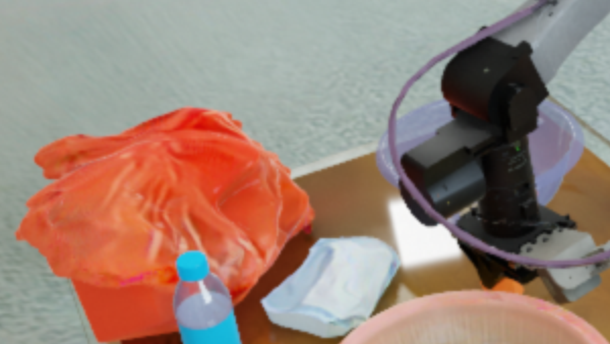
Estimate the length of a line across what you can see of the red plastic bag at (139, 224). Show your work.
Physical size ≈ 24.2 cm
Edges: (71, 279), (248, 138)
Size in pixels = √((248 − 71)² + (279 − 138)²) = 226 px
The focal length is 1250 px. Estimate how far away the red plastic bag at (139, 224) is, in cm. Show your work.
Distance = focal length × physical size ÷ size in pixels = 1250 × 24.2 ÷ 226 = 133.8 cm
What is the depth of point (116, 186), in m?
1.331
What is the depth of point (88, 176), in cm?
135.4
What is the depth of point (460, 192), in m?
1.151
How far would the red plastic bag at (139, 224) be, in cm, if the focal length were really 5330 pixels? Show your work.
Distance = focal length × physical size ÷ size in pixels = 5330 × 24.2 ÷ 226 = 570.7 cm
